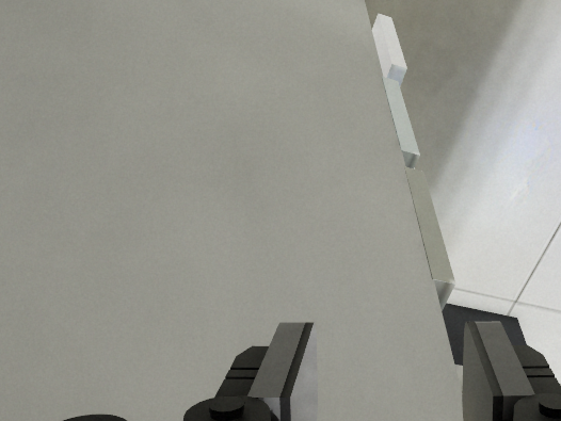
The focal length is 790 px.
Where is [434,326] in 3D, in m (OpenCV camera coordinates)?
(0.081, 0.061, 0.407)

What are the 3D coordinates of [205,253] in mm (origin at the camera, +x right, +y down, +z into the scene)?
(-36, 22, 408)

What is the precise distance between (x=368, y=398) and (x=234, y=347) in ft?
0.21

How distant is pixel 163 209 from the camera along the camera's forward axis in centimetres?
42.9

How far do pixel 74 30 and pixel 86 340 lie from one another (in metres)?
0.30

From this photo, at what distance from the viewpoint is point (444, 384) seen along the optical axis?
0.37 m

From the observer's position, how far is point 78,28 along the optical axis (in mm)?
576

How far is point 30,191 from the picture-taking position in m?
0.41

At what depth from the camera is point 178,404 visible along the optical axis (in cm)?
32.3

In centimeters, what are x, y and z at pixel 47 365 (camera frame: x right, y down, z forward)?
(-8.8, 6.0, 32.5)

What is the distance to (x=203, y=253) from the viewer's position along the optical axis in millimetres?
408

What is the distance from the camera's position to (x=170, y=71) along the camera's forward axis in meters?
0.56

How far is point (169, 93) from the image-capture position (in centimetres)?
53.6

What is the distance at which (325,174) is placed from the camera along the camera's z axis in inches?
19.97

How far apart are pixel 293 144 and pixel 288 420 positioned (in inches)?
16.26
